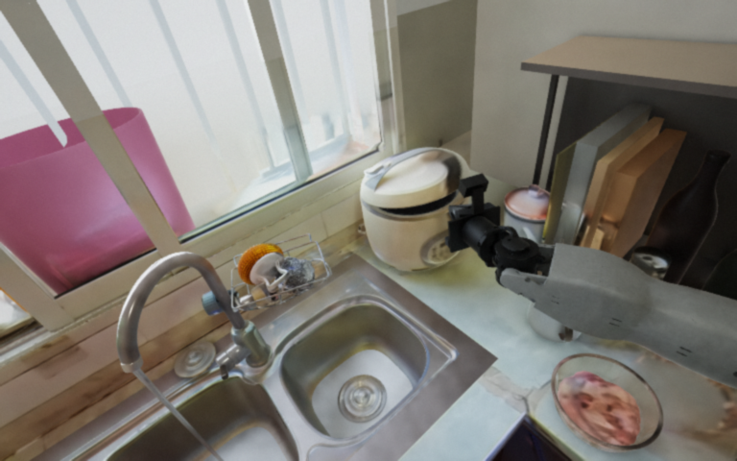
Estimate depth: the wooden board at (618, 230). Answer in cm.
68.7
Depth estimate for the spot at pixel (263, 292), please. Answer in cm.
62.9
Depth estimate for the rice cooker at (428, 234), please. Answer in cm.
79.2
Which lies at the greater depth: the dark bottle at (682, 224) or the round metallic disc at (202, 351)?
round metallic disc
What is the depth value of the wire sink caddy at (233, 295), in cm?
65.1
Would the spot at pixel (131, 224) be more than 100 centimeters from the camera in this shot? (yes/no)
no
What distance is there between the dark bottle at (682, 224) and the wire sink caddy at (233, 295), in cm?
82.8
